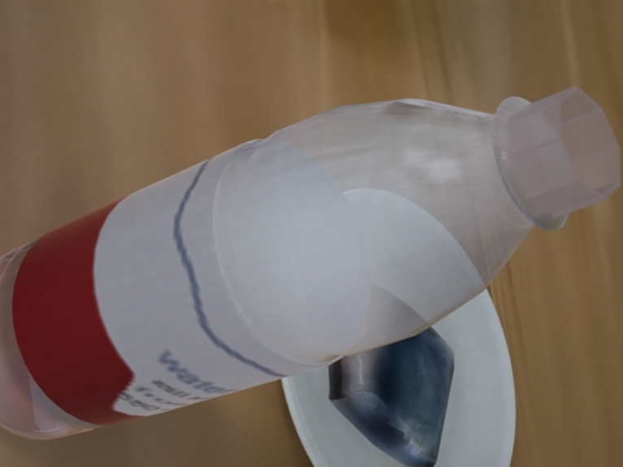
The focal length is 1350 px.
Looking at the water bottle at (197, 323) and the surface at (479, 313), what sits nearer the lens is the water bottle at (197, 323).
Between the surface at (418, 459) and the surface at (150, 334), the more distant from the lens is the surface at (418, 459).
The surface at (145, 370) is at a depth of 0.367 m.
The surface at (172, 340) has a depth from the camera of 0.355 m.
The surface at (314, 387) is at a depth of 0.533 m.
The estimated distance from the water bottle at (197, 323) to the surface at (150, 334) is 0.018 m.
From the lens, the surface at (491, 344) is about 0.617 m away.
